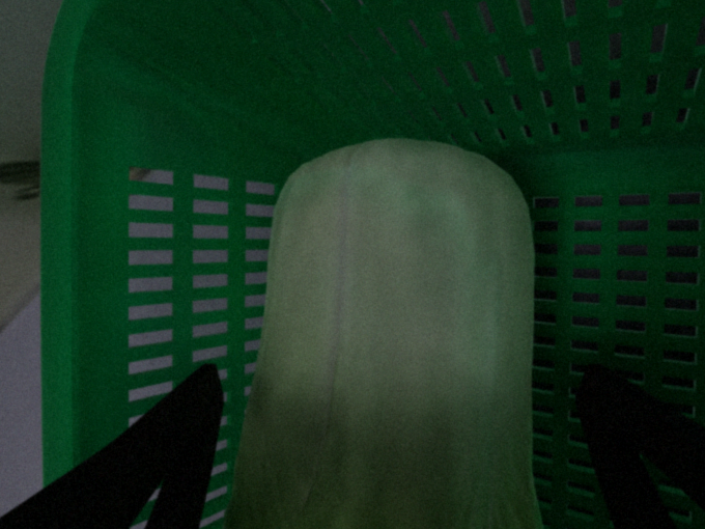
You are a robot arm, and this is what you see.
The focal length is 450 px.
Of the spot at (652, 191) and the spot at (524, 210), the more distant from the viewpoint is the spot at (652, 191).
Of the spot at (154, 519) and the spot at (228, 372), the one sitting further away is the spot at (228, 372).
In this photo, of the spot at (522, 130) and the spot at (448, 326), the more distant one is the spot at (522, 130).
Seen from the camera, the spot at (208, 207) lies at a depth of 22.2 centimetres.
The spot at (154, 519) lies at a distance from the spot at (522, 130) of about 13.1 centimetres.
